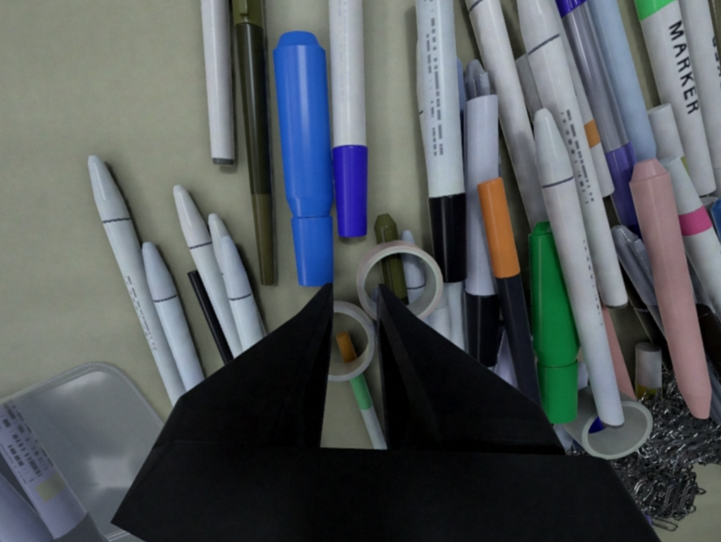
<question>which one is more distant the green highlighter at (552, 331) or the white pen at (565, 229)</question>
<answer>The green highlighter.</answer>
<question>Depth of the tape roll at (433, 273) from the viewer?</question>
<answer>144 millimetres.</answer>
<question>Given the spot at pixel (103, 217) and the white marker at (434, 1), return the one closer to the camera.</question>
<answer>The white marker at (434, 1).</answer>
<question>Estimate the camera's range to the spot at pixel (700, 271).</question>
<answer>162 millimetres.</answer>
